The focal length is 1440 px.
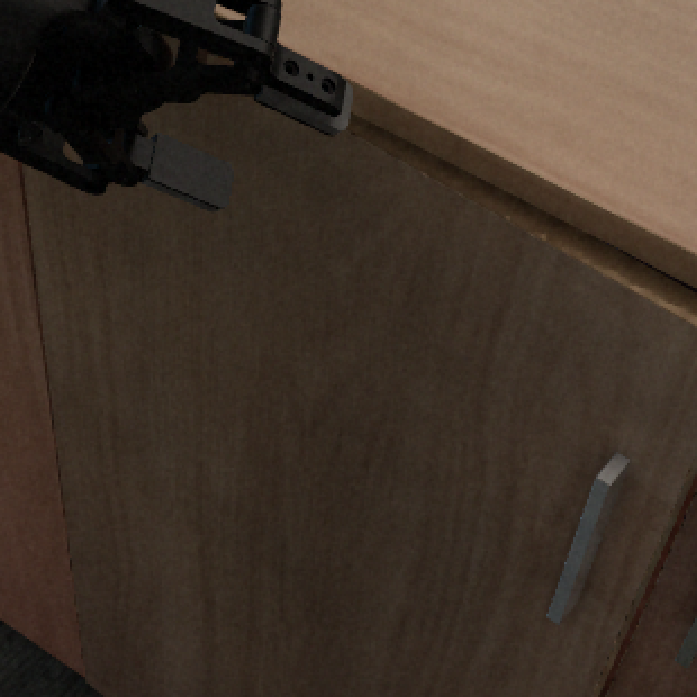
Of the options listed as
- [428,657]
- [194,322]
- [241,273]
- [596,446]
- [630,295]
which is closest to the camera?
[630,295]

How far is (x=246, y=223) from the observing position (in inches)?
30.53

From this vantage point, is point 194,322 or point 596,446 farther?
point 194,322

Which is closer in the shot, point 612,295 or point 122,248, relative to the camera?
point 612,295

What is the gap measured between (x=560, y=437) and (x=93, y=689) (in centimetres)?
85.0

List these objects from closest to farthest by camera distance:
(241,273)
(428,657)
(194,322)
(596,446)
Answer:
1. (596,446)
2. (241,273)
3. (194,322)
4. (428,657)

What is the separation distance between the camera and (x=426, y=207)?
2.224ft

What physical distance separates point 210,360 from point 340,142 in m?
0.236

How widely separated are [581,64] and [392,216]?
11.8cm

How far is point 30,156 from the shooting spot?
59.2 cm

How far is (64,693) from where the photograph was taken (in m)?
1.425

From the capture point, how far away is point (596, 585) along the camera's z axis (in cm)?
77.1

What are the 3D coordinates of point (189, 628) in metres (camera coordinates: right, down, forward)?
(-0.125, 0.222, 1.146)

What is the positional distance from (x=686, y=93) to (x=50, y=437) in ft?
1.967

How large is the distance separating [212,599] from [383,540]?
24.9cm

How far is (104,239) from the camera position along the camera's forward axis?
2.874 feet

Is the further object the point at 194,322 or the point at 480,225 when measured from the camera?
the point at 194,322

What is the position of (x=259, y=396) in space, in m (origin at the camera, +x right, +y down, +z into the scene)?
(-0.053, 0.029, 0.872)

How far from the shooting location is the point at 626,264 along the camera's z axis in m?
0.636

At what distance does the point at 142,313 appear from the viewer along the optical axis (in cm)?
90.0

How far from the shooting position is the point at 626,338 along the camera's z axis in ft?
2.118

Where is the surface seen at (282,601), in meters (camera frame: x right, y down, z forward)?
(-0.047, 0.178, 1.017)
